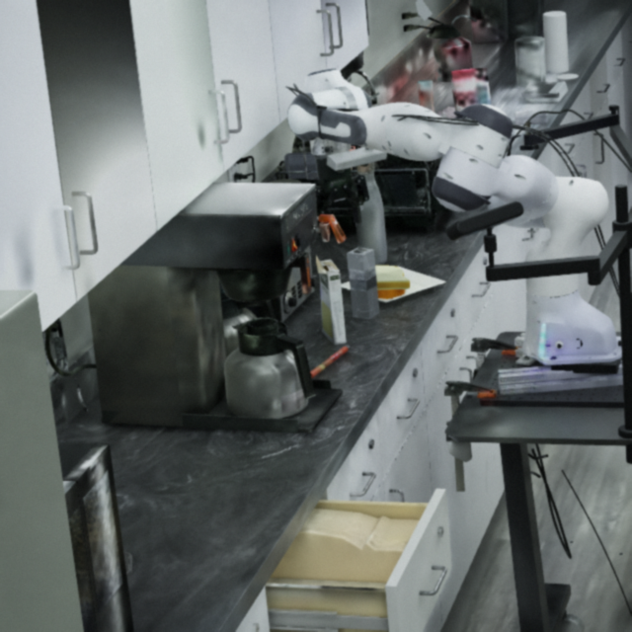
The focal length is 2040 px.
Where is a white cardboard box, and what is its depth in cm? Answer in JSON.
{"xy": [329, 308], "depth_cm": 442.3}
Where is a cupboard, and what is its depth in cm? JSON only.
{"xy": [194, 136], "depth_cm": 393.8}
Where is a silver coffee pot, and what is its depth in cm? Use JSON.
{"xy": [254, 382], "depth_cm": 398.6}
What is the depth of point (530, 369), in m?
4.362
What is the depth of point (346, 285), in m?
4.767
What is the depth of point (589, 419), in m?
4.229
